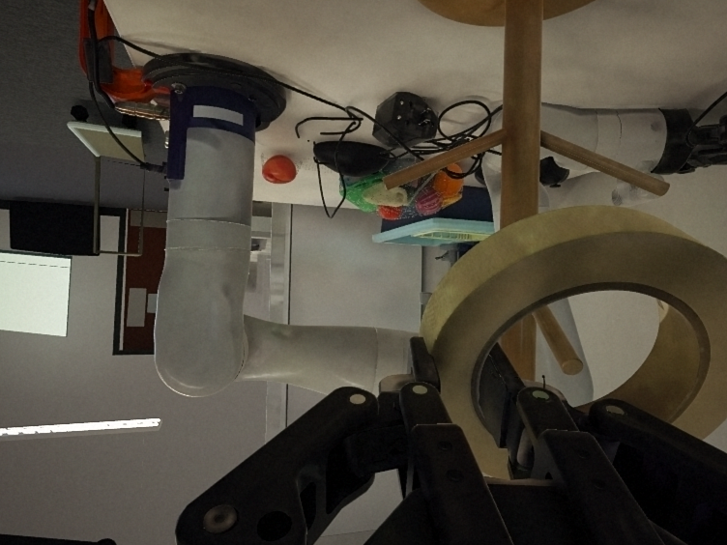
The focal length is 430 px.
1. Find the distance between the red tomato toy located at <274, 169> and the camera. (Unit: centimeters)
It's 75.3 centimeters away.
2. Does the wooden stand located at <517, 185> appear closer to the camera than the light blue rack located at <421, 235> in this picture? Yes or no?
yes
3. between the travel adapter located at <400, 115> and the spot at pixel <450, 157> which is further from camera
Looks like the travel adapter located at <400, 115>.
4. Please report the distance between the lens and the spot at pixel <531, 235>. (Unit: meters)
It's 0.141 meters away.
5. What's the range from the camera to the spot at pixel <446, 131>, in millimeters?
636 millimeters from the camera.
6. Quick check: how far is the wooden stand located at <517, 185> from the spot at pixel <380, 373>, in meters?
Roughly 0.293 meters in a straight line.
